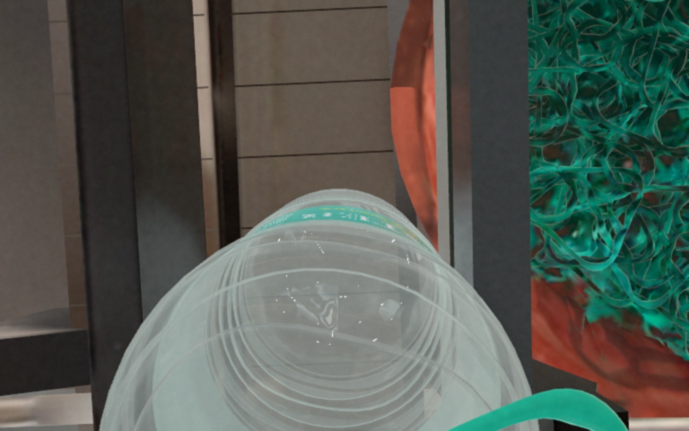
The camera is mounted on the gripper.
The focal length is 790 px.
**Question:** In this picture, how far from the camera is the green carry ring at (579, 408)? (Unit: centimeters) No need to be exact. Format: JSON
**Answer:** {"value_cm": 10}

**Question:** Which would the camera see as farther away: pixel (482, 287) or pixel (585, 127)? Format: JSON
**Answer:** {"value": "pixel (585, 127)"}

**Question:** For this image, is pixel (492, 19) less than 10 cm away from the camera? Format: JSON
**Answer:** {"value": false}

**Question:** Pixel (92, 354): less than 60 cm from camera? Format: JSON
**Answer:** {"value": true}

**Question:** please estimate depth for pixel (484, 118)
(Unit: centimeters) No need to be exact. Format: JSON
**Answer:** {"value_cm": 26}

